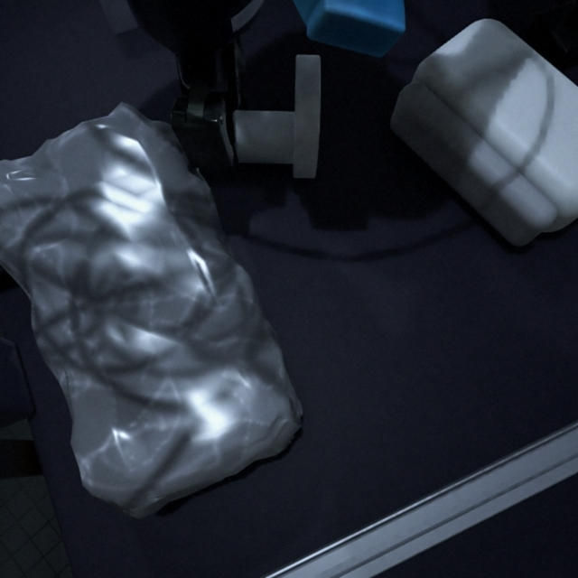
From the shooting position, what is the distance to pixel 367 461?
37.4 centimetres

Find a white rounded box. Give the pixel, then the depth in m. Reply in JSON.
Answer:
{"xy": [499, 125], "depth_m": 0.382}

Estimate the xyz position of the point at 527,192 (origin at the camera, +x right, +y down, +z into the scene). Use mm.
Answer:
(174, -70, 371)

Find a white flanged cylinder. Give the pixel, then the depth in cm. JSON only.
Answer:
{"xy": [293, 135], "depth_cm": 41.4}

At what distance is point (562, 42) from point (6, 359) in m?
0.526

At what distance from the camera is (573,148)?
374mm

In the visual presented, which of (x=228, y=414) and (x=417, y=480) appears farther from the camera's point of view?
(x=417, y=480)

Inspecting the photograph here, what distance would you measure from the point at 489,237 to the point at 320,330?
0.538 ft

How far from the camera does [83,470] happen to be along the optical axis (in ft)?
0.990

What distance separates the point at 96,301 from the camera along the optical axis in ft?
0.998

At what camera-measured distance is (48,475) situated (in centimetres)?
37.0

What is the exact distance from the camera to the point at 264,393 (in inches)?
12.35

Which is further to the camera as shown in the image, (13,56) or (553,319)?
(13,56)

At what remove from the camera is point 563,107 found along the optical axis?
1.261ft

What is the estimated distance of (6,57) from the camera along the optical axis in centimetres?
47.4

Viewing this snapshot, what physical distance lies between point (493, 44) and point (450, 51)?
3.5 centimetres

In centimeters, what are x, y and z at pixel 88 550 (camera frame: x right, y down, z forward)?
(-14.1, 18.3, 35.6)

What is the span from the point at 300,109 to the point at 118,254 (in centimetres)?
16.3
